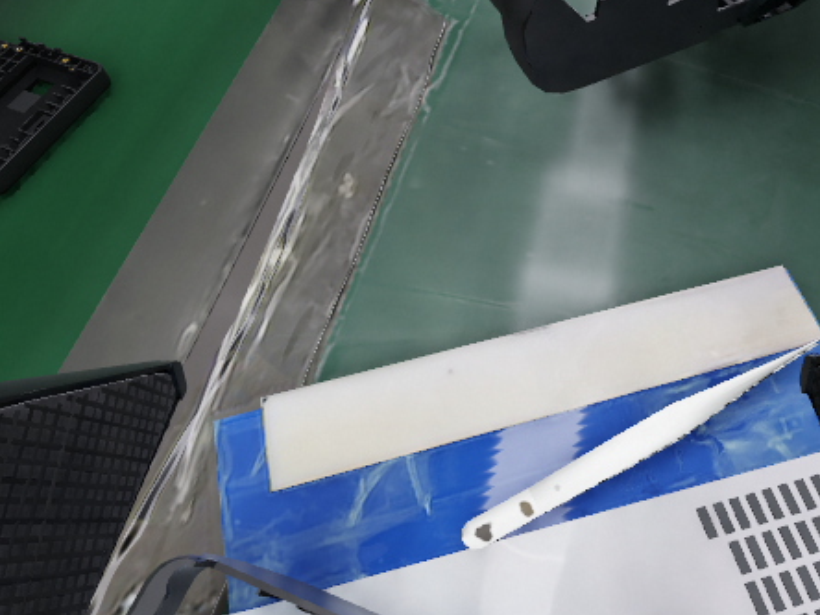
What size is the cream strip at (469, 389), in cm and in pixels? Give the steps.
Real span ~ 19.2 cm
Endpoints: (264, 445), (801, 299)
Span in the image = sqrt((801 - 264)**2 + (445 - 299)**2) = 556 px
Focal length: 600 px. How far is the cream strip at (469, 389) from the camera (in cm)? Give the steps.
Depth = focal length * real span / span in the image = 600 * 19.2 / 556 = 20.7 cm
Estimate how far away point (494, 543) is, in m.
0.18
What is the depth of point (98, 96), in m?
0.28
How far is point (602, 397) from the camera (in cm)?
19.9
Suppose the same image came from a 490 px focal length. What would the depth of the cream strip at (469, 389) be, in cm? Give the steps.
Depth = focal length * real span / span in the image = 490 * 19.2 / 556 = 16.9 cm
